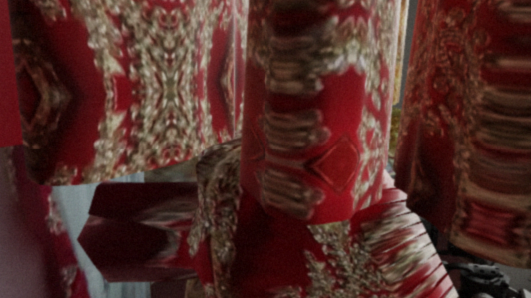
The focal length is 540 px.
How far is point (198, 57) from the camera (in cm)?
44.0
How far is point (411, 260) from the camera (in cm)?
59.3
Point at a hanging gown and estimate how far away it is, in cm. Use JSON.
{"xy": [296, 78], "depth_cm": 32.2}
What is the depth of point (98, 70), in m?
0.34
